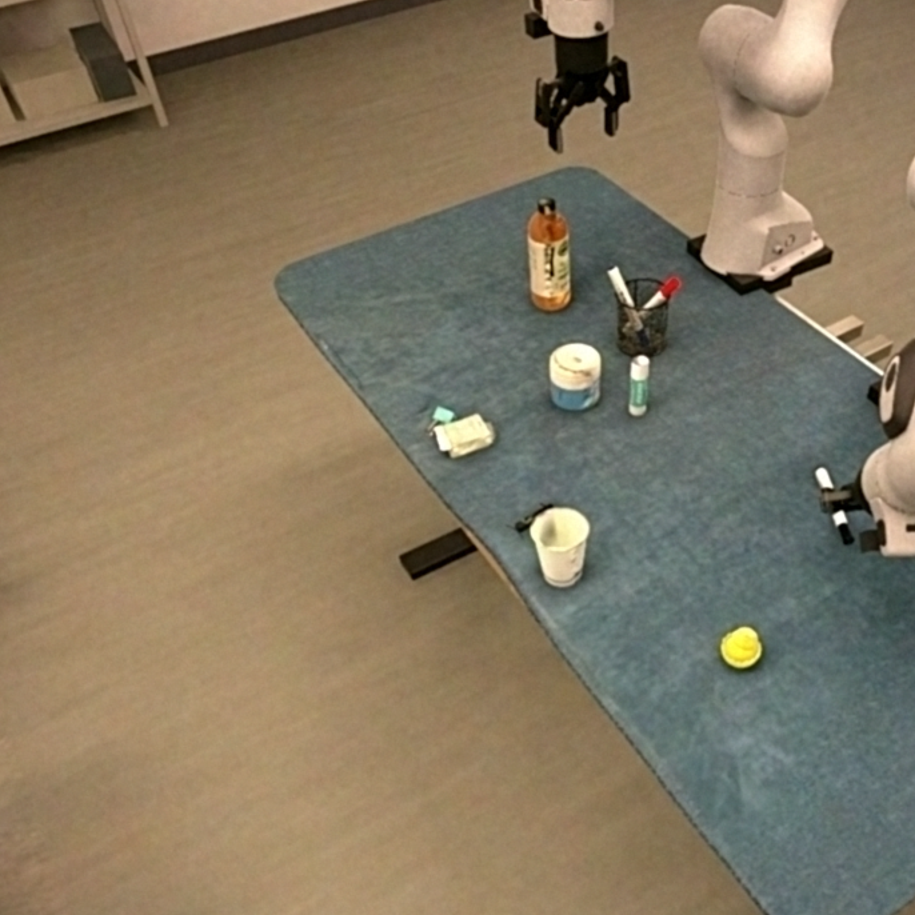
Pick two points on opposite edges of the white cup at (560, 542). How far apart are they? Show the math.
Real size ≈ 10.4 cm
Endpoints: (560, 508), (560, 586)
Size in the image = 586 − 508 = 78 px
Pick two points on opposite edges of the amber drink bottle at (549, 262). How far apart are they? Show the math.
Real size ≈ 16.2 cm
Endpoints: (547, 215), (551, 309)
Size in the image = √((551 − 547)² + (309 − 215)²) = 94 px
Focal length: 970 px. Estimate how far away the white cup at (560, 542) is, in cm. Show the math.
Depth = focal length × real size / size in the image = 970 × 10.4 / 78 = 129.3 cm
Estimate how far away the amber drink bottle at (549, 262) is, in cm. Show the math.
Depth = focal length × real size / size in the image = 970 × 16.2 / 94 = 167.2 cm
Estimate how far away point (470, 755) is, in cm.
197.9
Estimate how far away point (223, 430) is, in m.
2.64
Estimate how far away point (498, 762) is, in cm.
196.8
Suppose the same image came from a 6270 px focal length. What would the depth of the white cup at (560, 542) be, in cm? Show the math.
Depth = focal length × real size / size in the image = 6270 × 10.4 / 78 = 836.0 cm
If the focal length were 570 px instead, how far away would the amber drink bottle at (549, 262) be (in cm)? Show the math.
Depth = focal length × real size / size in the image = 570 × 16.2 / 94 = 98.2 cm
